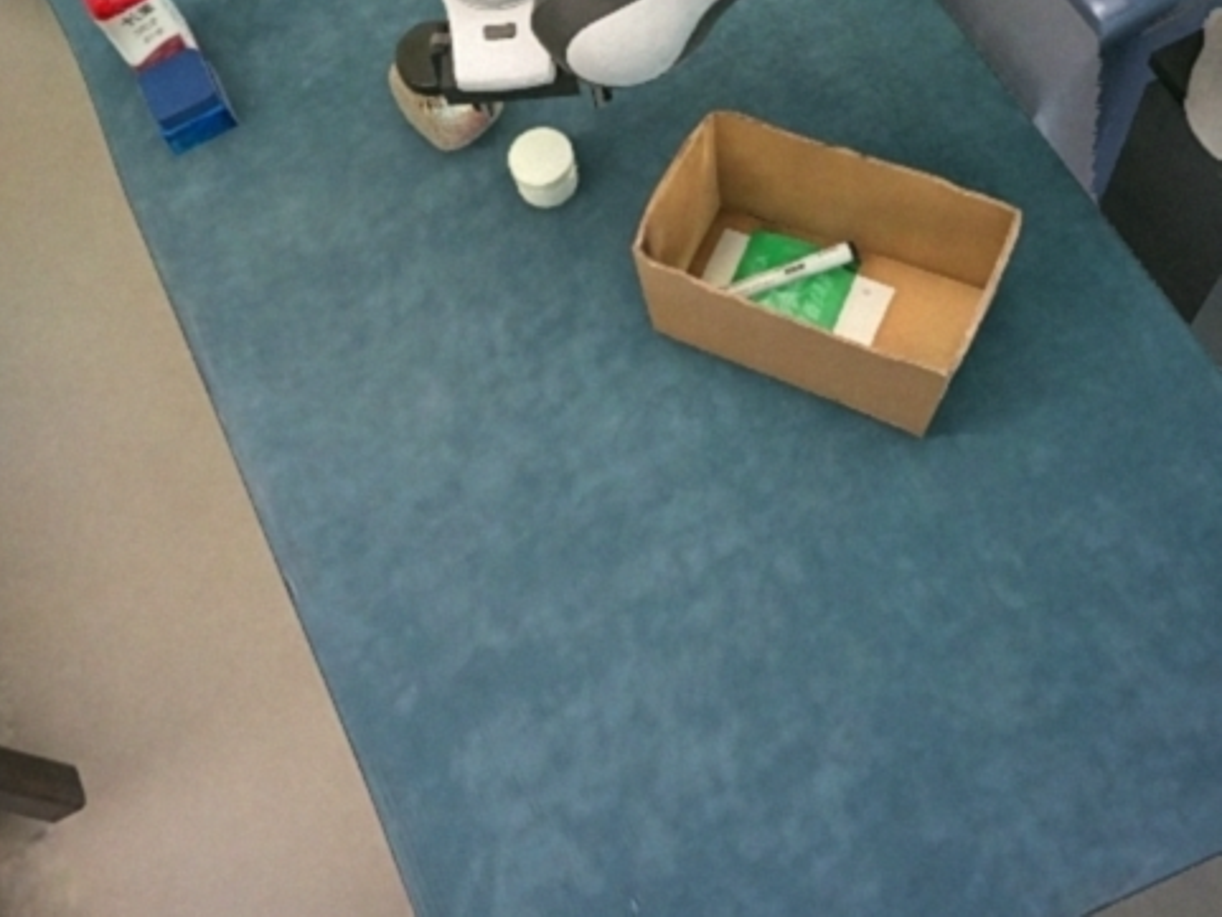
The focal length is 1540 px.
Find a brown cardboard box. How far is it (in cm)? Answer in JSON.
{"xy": [931, 262], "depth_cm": 119.5}
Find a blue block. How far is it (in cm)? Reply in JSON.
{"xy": [207, 110], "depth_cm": 138.6}
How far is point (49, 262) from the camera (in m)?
2.314
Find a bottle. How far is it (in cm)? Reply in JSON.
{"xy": [143, 8], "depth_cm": 133.7}
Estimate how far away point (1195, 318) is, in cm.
135.3
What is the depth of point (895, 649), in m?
1.111
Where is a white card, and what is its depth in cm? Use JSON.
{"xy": [857, 318], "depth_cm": 120.7}
